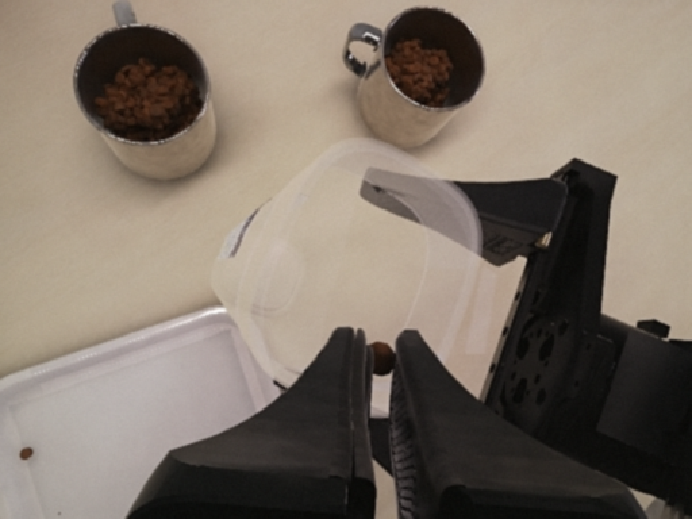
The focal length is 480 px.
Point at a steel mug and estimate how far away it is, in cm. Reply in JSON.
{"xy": [388, 103], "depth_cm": 36.1}
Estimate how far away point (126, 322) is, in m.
0.36
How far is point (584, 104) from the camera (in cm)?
46.5
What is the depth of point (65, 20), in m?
0.38
